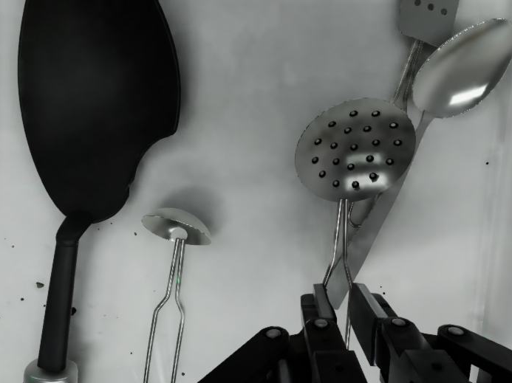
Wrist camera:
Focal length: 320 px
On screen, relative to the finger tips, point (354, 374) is lower.
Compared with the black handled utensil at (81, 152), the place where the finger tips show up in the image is lower.
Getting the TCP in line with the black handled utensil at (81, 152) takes 13.1 cm to the left and 7.6 cm up.
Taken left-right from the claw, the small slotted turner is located 4.8 cm to the right.
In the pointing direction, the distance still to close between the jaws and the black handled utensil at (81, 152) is 1.8 cm.
